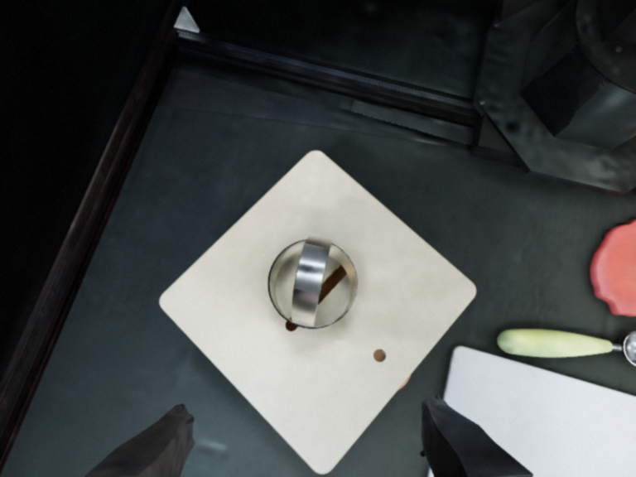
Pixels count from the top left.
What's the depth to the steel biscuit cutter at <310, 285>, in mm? 162 millimetres
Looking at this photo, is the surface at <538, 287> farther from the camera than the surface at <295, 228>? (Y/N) Y
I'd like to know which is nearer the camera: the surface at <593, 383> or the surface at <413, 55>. the surface at <593, 383>
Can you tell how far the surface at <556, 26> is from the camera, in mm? 317 millimetres
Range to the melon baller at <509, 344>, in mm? 325 millimetres
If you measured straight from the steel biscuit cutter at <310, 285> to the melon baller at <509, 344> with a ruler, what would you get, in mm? 245 millimetres
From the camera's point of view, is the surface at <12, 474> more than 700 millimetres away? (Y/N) N
